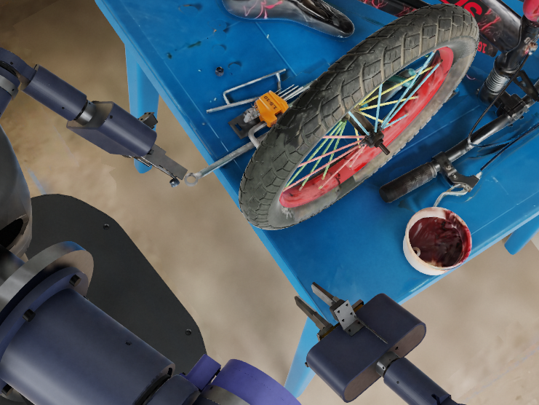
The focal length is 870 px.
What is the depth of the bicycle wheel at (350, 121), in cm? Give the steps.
True span ≈ 41.1 cm
Opposite edges: (247, 219), (467, 11)
Apparent span = √((467 - 247)² + (219 - 11)²) = 303 px
Distance = focal length × true span / apparent span = 870 × 41.1 / 303 = 118.0 cm
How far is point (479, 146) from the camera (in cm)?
148.3
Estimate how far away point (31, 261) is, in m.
0.755
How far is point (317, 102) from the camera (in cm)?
106.7
